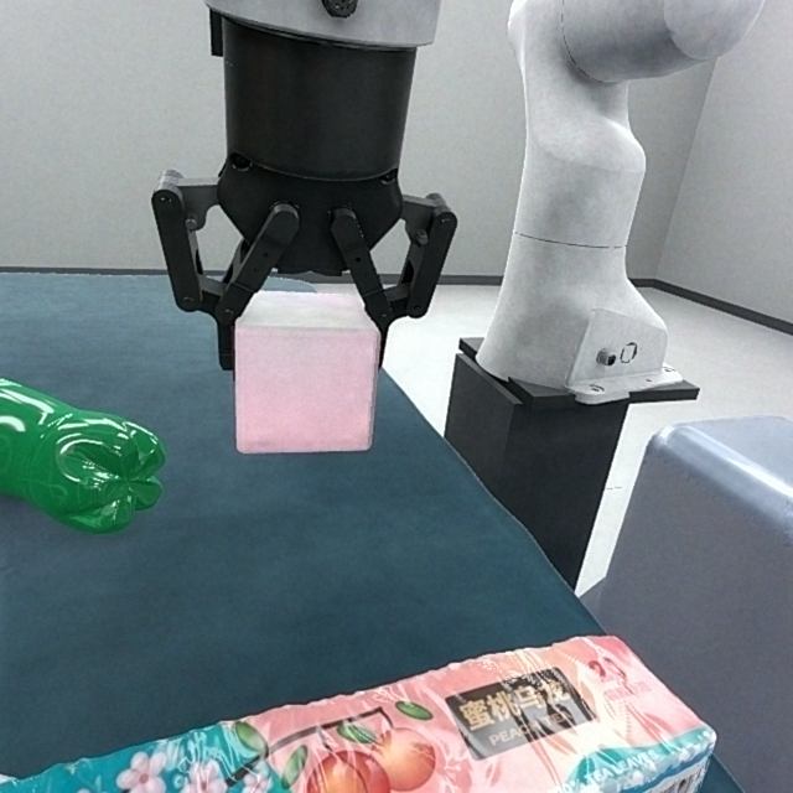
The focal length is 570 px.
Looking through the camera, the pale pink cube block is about 28.4 cm away.
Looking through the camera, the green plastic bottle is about 29.3 cm away.
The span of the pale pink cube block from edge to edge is 7.0 cm.
